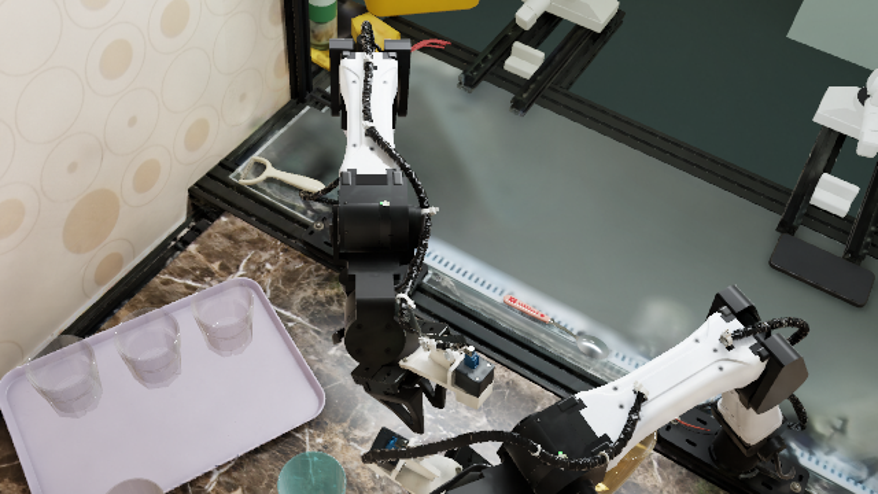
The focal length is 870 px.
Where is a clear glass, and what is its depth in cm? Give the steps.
Location: (77, 384)
Opposite edges: (41, 343), (97, 405)
Span in the image = sqrt((97 - 41)^2 + (405 - 343)^2) = 84 px
Real span ≈ 11.1 cm
Distance = focal length * real span / span in the image = 870 * 11.1 / 84 = 115.0 cm
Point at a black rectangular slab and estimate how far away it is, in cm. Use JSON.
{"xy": [810, 268], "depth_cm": 141.5}
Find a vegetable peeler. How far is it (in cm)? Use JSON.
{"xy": [272, 172], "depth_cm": 144.1}
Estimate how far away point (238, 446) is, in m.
1.154
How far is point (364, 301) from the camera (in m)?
0.785
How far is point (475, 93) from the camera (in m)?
1.634
